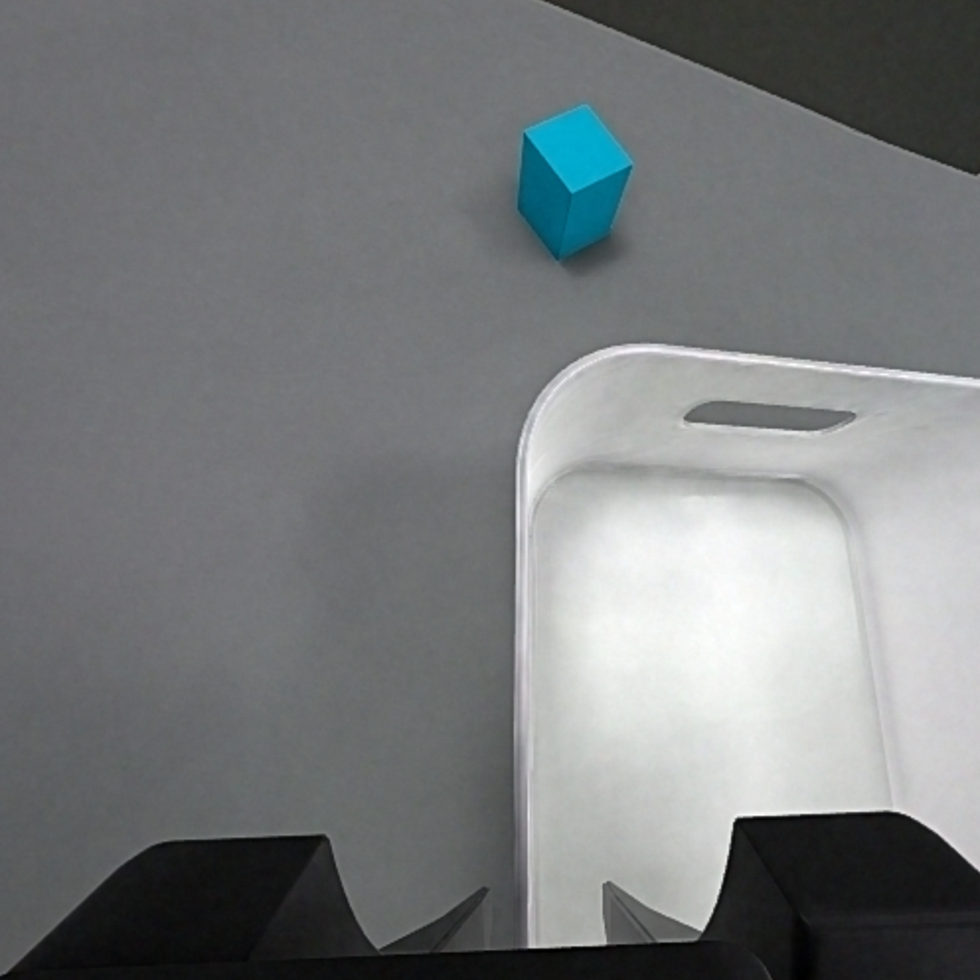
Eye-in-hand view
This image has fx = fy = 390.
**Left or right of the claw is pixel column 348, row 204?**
The side of the gripper that pixel column 348, row 204 is on is the left.

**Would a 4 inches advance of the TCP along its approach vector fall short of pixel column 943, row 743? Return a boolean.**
false

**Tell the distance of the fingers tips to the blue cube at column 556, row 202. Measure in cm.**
The blue cube at column 556, row 202 lies roughly 28.7 centimeters from the fingertips.

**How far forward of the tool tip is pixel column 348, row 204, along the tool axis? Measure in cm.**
The forward distance from the fingertips along the gripper's pointing direction to pixel column 348, row 204 is 12.9 centimeters.

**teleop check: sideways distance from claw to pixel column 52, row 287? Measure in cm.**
The sideways correction needed to align the end effector with pixel column 52, row 287 is 22.6 centimeters to the left.

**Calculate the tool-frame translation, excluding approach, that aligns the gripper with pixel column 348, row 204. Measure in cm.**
To line the gripper up with pixel column 348, row 204 in its own frame, it should move 10.4 centimeters to the left and 27.2 centimeters up.

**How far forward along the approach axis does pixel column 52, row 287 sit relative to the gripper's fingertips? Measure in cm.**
The axial distance from the jaws to pixel column 52, row 287 is 9.2 centimeters.

